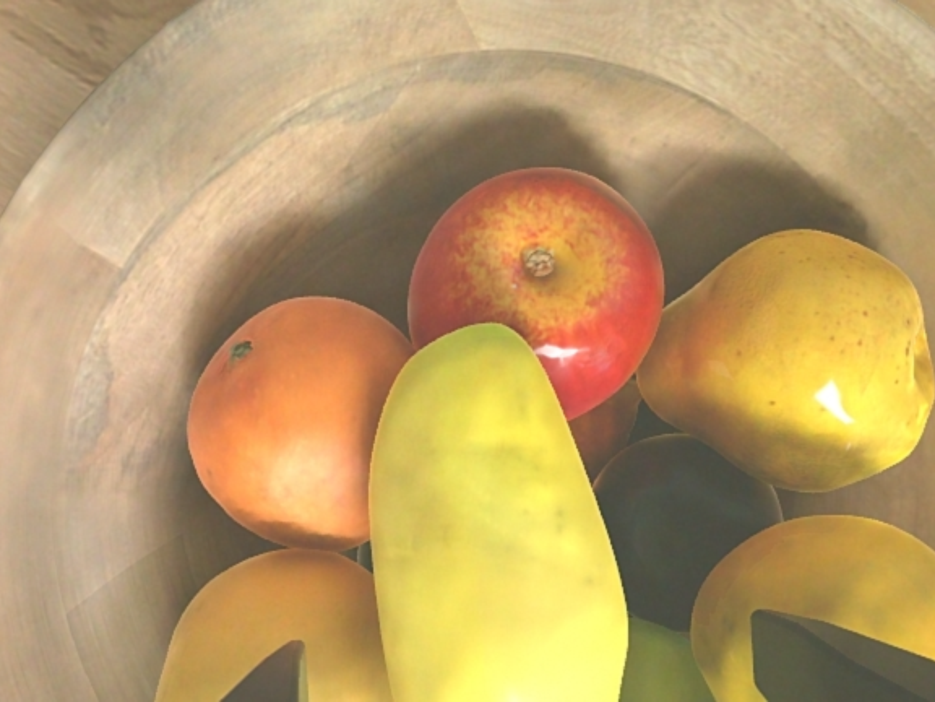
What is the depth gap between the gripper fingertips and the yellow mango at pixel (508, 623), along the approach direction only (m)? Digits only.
0.020
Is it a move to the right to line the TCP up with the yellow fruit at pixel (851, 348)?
yes
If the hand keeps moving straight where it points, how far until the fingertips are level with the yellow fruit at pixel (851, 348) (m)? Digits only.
0.054
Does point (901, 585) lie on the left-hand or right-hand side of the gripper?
right
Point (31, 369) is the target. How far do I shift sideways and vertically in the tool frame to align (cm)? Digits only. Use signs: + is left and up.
12.1, 5.3
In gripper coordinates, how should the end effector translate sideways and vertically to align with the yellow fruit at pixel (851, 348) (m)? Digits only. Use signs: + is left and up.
-0.093, 0.059
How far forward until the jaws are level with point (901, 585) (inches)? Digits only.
1.3
